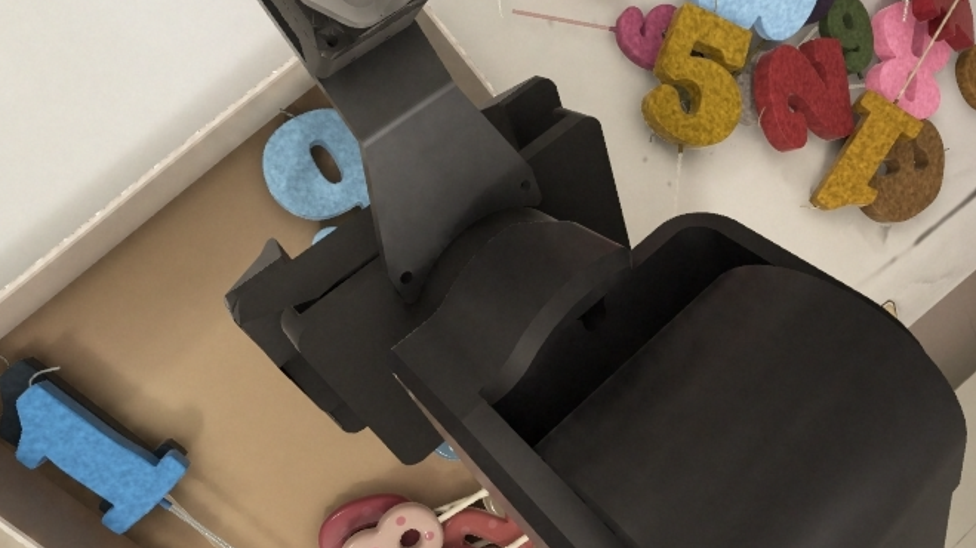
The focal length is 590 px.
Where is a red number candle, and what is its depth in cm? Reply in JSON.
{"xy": [824, 82], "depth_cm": 35.8}
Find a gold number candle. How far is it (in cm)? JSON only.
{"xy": [673, 125], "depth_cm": 31.5}
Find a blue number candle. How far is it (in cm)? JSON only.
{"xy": [58, 437], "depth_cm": 22.4}
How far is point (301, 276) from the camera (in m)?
0.16
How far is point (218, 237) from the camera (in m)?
0.26
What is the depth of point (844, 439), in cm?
9.2
